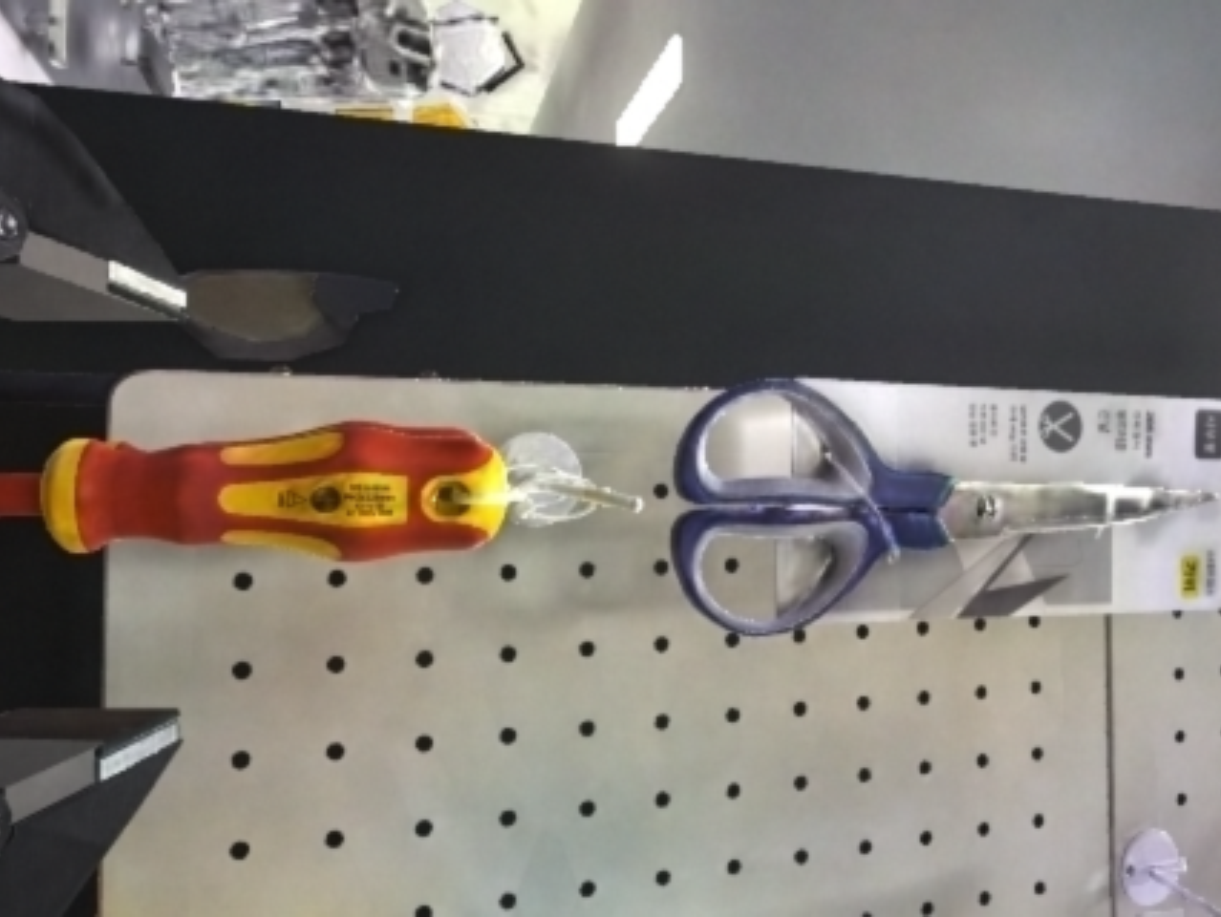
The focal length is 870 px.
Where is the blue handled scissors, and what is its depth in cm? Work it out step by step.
Location: (1182, 525)
Edges: (1004, 389), (1004, 616)
Size in pixels = 616 - 389 = 227 px
True size ≈ 7.2 cm
Depth = focal length × true size / size in pixels = 870 × 7.2 / 227 = 27.6 cm
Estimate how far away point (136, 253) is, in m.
0.130
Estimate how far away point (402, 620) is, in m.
0.300
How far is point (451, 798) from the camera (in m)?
0.303
